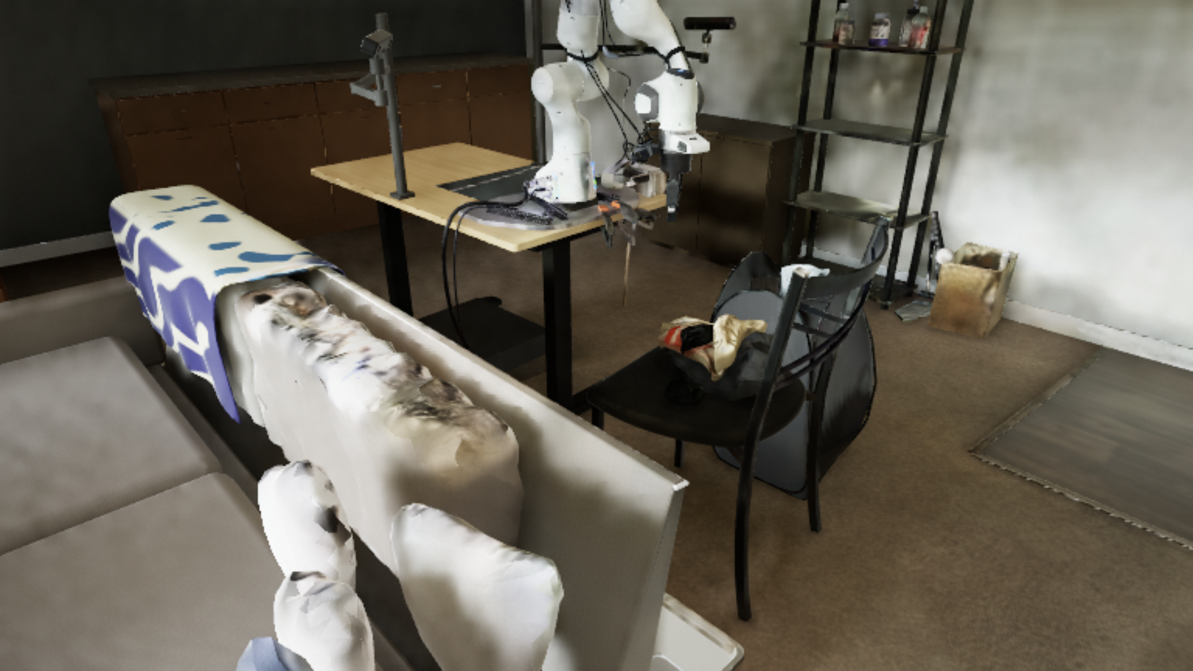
farther of the tall shelves @ (810, 199) and the black chair @ (653, 375): the tall shelves
d(the black chair @ (653, 375), the tall shelves @ (810, 199)): 2.1 m
width across the open carton @ (956, 298): 0.3 m
